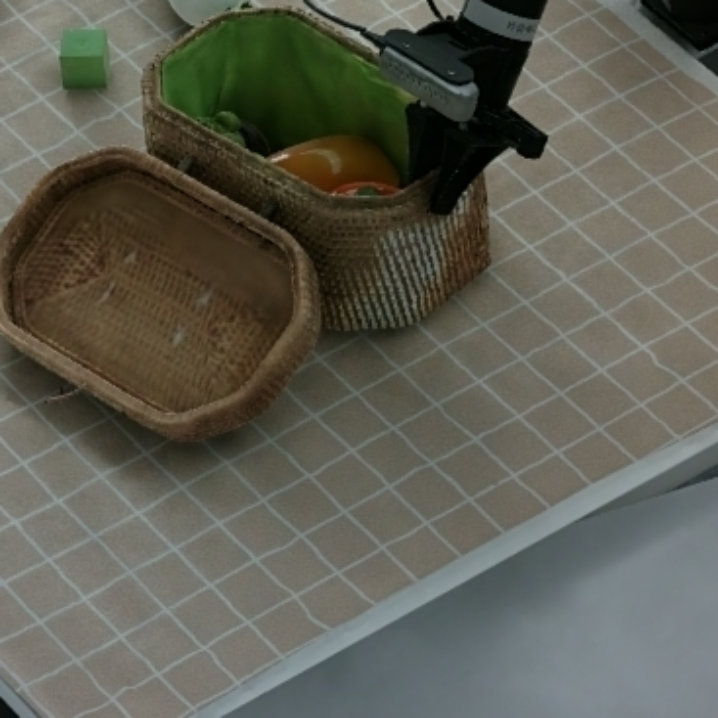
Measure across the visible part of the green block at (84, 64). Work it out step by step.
Actual size ≈ 4.8 cm
Endpoints: (84, 29), (84, 89)
Size in pixels = 89 - 29 = 60 px
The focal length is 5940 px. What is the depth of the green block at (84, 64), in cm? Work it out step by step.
Distance = focal length * actual size / size in pixels = 5940 * 4.8 / 60 = 475.2 cm
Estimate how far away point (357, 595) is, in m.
4.23
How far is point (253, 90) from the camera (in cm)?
454.9
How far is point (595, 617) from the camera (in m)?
4.20
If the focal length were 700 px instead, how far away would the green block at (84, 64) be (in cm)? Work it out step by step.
Distance = focal length * actual size / size in pixels = 700 * 4.8 / 60 = 56.0 cm
